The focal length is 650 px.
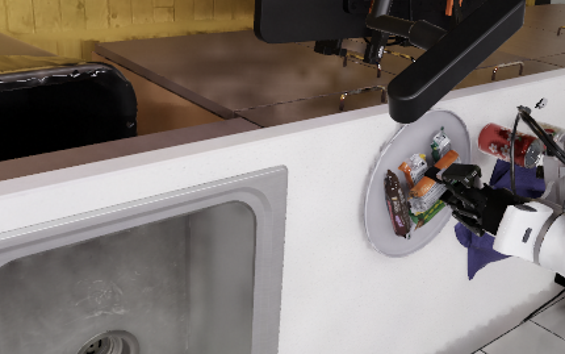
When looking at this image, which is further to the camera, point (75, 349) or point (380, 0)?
point (75, 349)

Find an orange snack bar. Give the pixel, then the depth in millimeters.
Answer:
[427, 188], 997 millimeters

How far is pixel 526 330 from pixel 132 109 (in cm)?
106.6

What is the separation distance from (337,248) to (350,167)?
136 millimetres

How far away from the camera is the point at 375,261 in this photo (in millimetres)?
1098

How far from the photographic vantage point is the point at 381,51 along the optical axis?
0.979 meters

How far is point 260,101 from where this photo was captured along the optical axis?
1106 millimetres

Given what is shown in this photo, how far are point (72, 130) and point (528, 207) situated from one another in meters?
0.852

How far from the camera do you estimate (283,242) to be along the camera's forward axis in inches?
36.72

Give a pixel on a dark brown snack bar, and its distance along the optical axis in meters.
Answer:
(401, 213), 1.049 meters

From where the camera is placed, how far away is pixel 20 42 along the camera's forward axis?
1262mm

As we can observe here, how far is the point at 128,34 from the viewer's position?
1.605 metres

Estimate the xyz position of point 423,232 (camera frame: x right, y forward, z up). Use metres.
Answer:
(0.253, 1.150, -0.099)

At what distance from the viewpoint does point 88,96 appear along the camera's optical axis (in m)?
1.184

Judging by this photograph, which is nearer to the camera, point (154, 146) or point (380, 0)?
point (380, 0)

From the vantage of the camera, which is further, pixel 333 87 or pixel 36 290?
pixel 333 87

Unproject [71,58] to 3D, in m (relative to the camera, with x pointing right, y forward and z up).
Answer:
(-0.349, 1.080, 0.196)

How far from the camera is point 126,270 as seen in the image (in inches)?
37.08

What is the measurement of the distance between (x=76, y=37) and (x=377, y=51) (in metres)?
0.847
